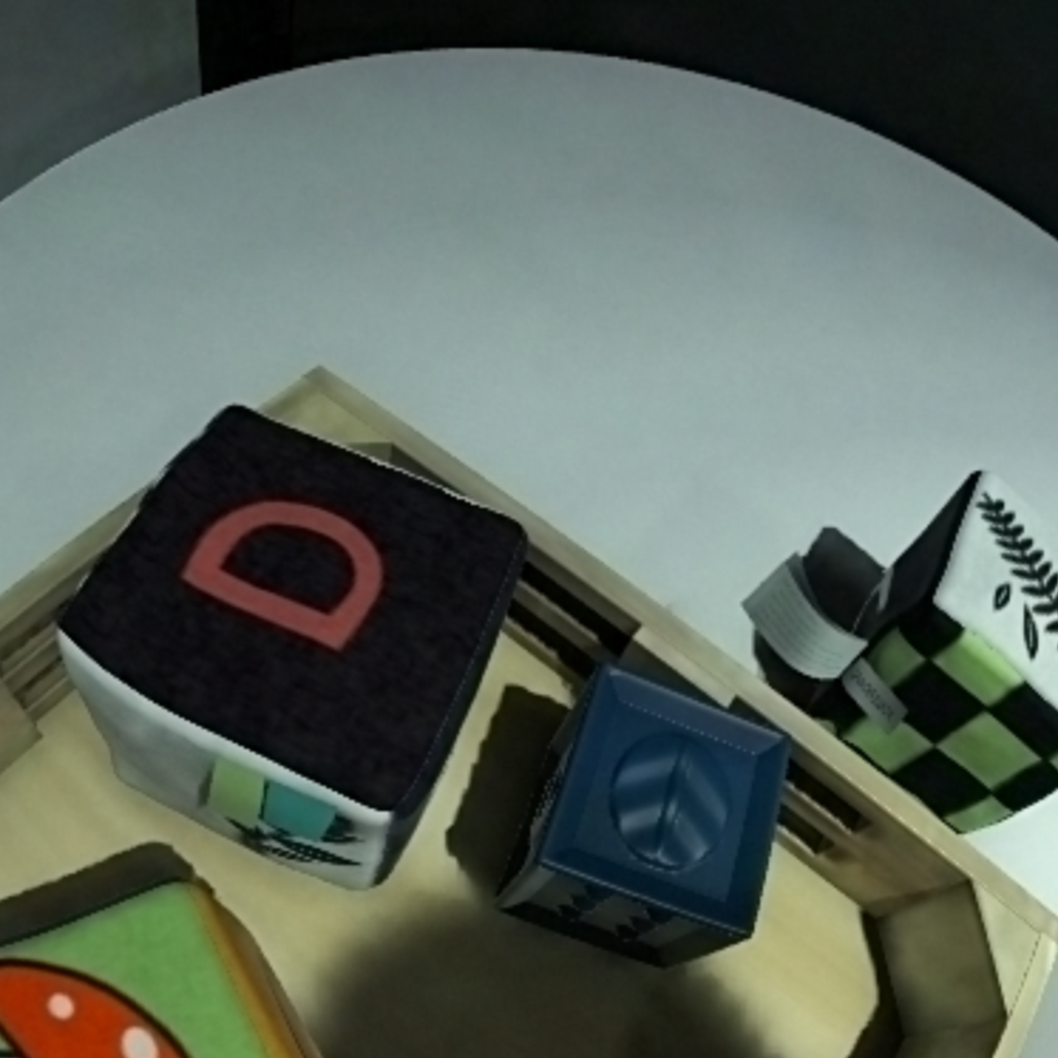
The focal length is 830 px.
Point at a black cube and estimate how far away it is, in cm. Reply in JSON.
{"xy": [228, 625], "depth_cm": 16.2}
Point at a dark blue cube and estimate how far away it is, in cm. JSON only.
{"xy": [631, 812], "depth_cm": 17.8}
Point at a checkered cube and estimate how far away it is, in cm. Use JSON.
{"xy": [1014, 716], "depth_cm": 19.0}
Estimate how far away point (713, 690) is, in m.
0.202
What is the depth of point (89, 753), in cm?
22.4
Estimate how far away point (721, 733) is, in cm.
19.2
